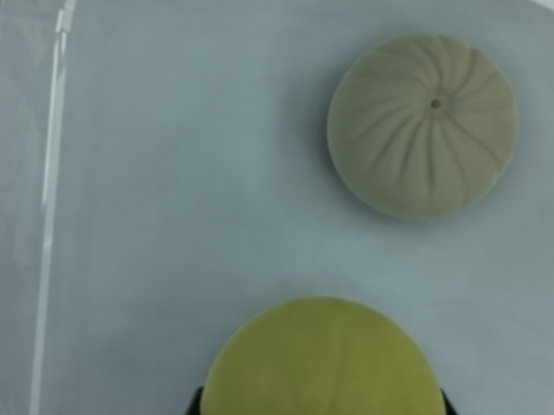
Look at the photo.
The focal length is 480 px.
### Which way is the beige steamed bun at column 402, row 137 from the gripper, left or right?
Right

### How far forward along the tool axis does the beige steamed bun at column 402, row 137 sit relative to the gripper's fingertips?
3.9cm

